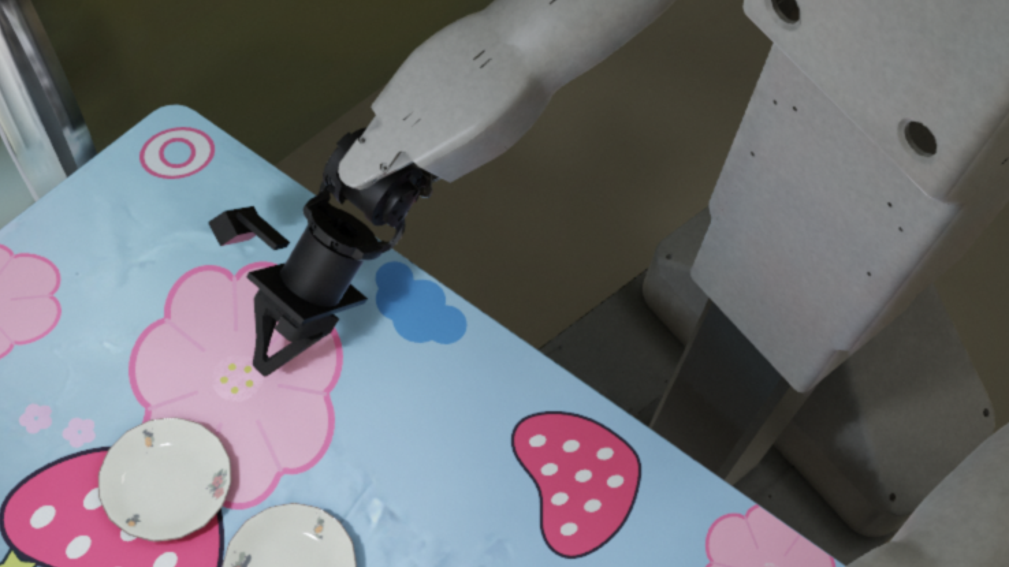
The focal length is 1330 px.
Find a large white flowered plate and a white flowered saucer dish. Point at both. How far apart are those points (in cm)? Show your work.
Large white flowered plate: at (179, 495), depth ≈ 120.4 cm
White flowered saucer dish: at (265, 556), depth ≈ 119.3 cm
Difference across the image ≈ 9.7 cm
Depth difference = 120.4 − 119.3 = 1.1 cm
Straight-line distance = √(difference across the image² + depth difference²) = √(9.7² + 1.1²) = 9.8 cm
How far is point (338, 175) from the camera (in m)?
1.11
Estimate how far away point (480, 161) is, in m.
1.15
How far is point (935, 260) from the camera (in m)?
1.06
